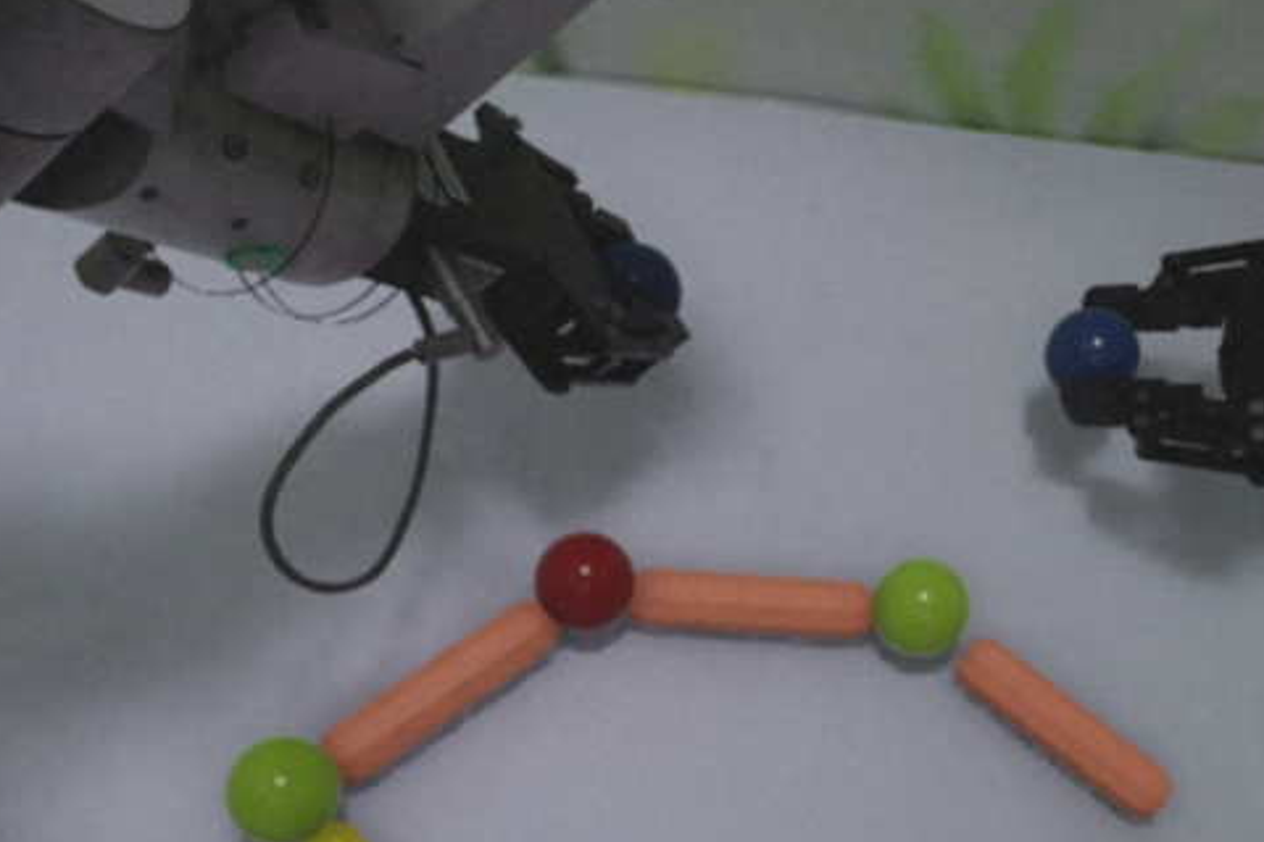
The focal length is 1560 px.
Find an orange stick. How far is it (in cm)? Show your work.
Pixel: (657, 590)
Endpoints: (634, 596), (871, 610)
Size in the image = sqrt((871 - 634)^2 + (610 - 596)^2) = 237 px
Actual size ≈ 8.1 cm
Depth = focal length * actual size / size in the image = 1560 * 8.1 / 237 = 53.3 cm
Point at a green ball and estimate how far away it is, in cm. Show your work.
Pixel: (936, 611)
Endpoints: (884, 572), (954, 641)
Size in the image = sqrt((954 - 884)^2 + (641 - 572)^2) = 98 px
Actual size ≈ 3.3 cm
Depth = focal length * actual size / size in the image = 1560 * 3.3 / 98 = 52.5 cm
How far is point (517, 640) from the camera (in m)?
0.505
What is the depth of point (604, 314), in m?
0.446
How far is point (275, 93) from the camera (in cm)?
33.1
